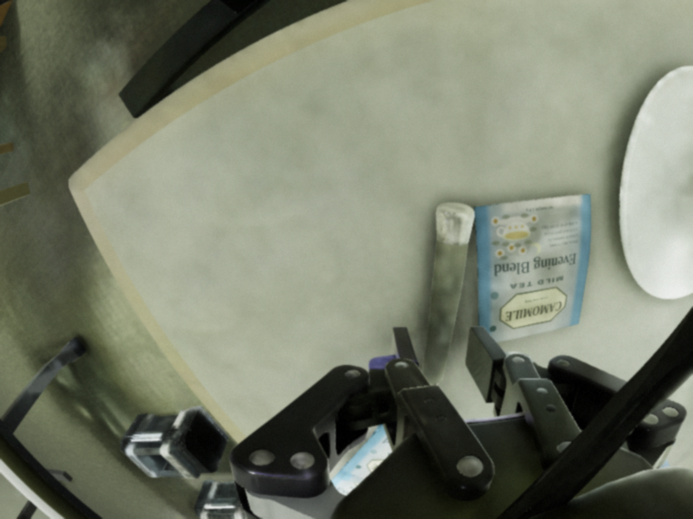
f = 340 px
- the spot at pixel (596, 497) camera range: 2.8 cm
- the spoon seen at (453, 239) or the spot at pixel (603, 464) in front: The spot at pixel (603, 464)
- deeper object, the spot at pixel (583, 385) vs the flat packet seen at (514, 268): The flat packet seen at (514, 268)
